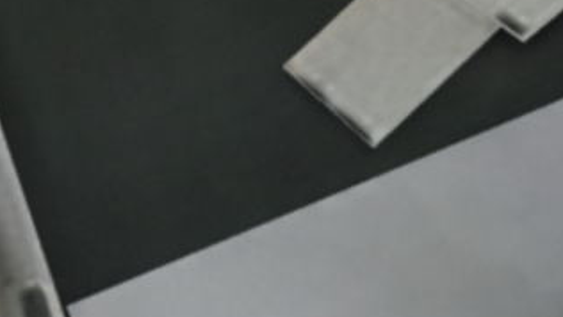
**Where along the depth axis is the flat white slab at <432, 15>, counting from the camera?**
2.39 meters

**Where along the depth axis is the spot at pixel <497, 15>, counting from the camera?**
2.37 meters

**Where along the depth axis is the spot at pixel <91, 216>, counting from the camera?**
2.39 meters

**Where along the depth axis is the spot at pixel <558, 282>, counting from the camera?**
2.30 meters

